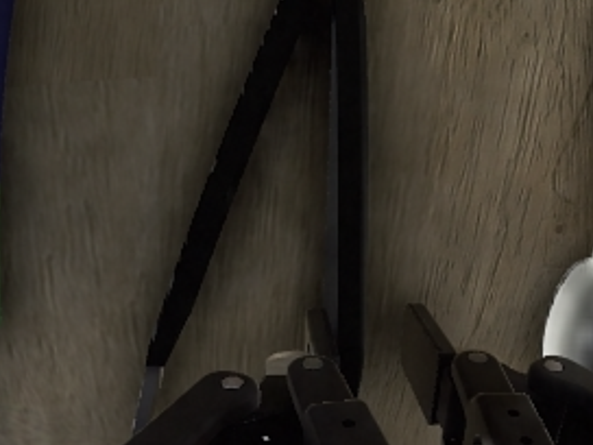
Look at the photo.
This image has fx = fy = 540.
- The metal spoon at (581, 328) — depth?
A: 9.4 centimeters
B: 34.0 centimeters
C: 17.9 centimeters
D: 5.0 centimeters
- C: 17.9 centimeters
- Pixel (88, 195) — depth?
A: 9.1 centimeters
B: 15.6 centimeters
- B: 15.6 centimeters
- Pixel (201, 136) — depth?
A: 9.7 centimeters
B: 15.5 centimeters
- B: 15.5 centimeters
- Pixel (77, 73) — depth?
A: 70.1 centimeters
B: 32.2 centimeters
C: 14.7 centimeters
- C: 14.7 centimeters
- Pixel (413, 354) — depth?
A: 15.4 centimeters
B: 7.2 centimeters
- A: 15.4 centimeters
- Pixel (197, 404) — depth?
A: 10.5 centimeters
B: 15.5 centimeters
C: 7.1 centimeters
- A: 10.5 centimeters
